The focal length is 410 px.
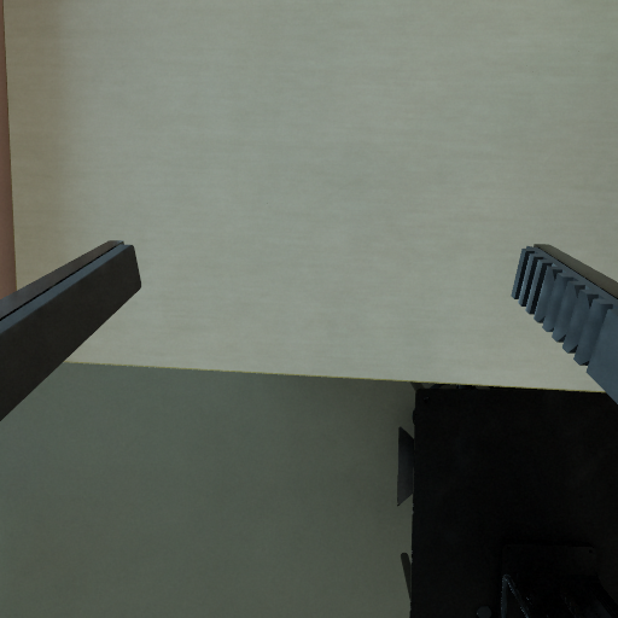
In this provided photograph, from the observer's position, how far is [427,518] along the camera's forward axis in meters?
0.786

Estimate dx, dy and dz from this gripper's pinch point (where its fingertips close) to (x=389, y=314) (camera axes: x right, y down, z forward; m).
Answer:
(0.062, 0.014, 0.234)

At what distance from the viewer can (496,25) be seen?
30.2cm

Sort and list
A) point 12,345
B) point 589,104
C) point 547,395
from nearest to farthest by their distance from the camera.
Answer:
1. point 12,345
2. point 589,104
3. point 547,395

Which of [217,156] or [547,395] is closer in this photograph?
[217,156]

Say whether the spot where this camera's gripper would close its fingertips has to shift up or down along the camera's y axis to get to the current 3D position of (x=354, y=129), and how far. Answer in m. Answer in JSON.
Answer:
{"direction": "up", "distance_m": 0.130}

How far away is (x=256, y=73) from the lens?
317 mm

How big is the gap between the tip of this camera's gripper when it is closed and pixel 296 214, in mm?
238

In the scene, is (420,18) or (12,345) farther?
(420,18)

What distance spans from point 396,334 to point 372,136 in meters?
0.158

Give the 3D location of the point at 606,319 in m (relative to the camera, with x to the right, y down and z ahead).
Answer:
(0.048, 0.002, 0.065)

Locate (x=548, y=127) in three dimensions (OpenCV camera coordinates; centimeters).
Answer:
(18.1, -13.8, 30.8)

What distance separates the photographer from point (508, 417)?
0.752 meters

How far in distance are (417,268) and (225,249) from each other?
157 mm

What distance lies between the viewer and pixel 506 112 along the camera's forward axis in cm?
30.9

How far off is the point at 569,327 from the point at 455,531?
33.90 inches

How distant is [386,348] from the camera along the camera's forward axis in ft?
1.104

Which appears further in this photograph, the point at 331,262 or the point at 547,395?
the point at 547,395

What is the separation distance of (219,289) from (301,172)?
4.57 inches

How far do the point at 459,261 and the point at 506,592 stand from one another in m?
0.729

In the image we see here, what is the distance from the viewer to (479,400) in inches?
29.58

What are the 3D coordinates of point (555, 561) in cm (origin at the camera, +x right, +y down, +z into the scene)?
(46.3, 47.5, 76.4)

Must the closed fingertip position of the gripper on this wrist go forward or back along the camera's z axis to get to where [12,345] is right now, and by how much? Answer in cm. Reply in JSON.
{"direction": "back", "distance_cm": 3.9}

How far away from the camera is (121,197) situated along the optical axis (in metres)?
0.335

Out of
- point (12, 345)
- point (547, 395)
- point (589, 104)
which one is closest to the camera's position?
point (12, 345)

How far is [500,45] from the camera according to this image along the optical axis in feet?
0.996

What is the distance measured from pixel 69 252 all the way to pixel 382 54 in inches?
11.74
